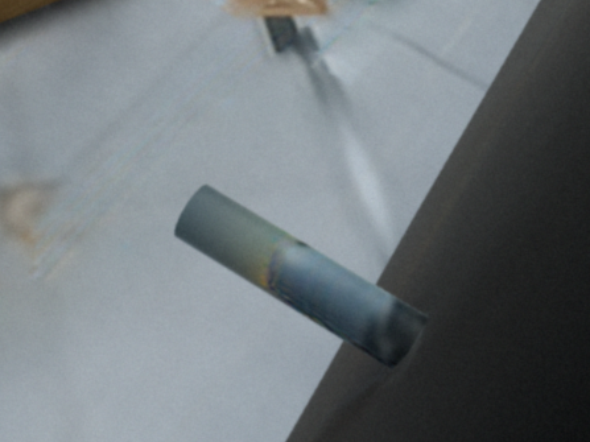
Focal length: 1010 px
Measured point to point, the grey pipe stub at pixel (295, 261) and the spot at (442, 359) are 7.3 centimetres apart.
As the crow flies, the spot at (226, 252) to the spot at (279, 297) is 2.3 centimetres.
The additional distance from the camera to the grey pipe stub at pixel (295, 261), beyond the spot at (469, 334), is 6.4 centimetres.
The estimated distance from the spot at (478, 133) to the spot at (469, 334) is 26.2 centimetres.
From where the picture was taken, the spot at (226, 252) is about 33.6 centimetres away.
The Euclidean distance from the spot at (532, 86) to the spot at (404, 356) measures 16.9 centimetres.
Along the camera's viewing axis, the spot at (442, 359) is 27.6 centimetres out.
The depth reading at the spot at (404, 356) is 32.4 centimetres.
